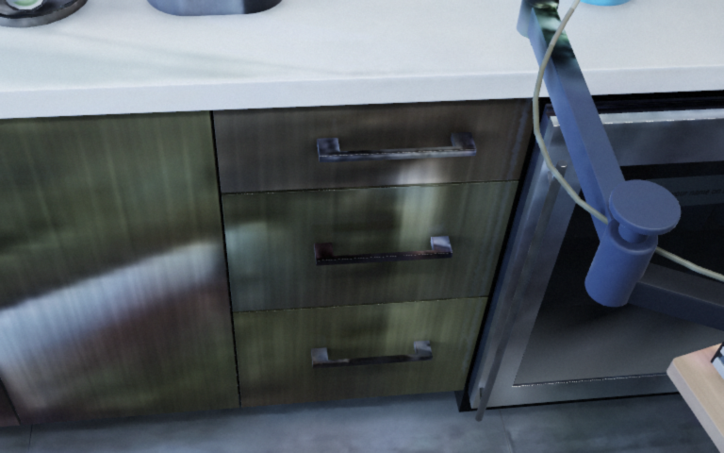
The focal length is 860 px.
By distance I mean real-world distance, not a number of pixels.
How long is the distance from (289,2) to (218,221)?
32.0 cm

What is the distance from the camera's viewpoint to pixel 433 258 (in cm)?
128.5

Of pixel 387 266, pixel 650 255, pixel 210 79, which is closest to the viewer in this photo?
pixel 650 255

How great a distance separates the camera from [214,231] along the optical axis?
123.5cm

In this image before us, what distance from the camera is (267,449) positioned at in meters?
1.652

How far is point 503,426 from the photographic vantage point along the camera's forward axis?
1.714 m

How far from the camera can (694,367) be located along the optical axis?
3.118 ft

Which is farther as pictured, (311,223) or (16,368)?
(16,368)

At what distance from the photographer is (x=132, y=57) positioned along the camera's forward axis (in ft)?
3.450

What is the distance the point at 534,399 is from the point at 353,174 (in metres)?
0.685

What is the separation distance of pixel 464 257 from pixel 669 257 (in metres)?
0.793

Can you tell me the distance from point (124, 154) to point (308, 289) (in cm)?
38.9

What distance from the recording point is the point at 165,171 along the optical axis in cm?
113.6

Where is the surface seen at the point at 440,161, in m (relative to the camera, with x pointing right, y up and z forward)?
(0.109, 0.089, 1.188)

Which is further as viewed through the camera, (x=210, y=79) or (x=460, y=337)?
(x=460, y=337)

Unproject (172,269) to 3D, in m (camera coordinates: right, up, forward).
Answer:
(-0.284, -0.064, 1.285)

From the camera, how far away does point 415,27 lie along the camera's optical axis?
1.124m

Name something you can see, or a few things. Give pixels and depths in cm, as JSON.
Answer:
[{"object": "drawer", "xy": [366, 349], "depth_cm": 151.0}]
